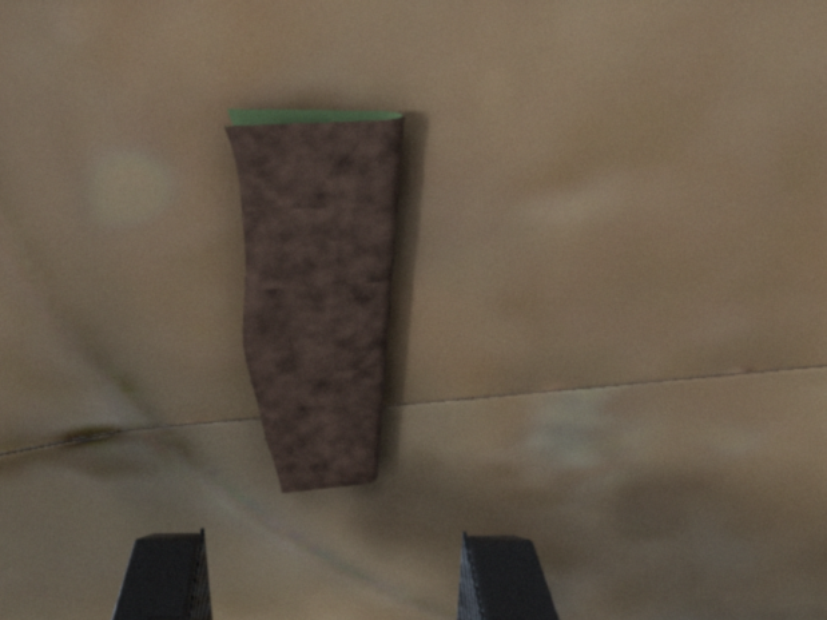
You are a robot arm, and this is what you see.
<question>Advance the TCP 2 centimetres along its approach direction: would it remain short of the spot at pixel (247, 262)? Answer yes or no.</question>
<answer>no</answer>
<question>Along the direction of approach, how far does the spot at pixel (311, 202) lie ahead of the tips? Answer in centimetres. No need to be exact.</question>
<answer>1 centimetre</answer>
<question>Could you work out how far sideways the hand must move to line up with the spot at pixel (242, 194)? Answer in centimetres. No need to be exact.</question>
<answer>1 centimetre to the left</answer>
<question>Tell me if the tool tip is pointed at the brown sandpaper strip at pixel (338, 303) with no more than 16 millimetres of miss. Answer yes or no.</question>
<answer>no</answer>
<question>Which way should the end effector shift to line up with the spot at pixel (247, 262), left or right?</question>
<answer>left</answer>
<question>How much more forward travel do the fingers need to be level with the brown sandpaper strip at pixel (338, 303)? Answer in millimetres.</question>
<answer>12 millimetres</answer>
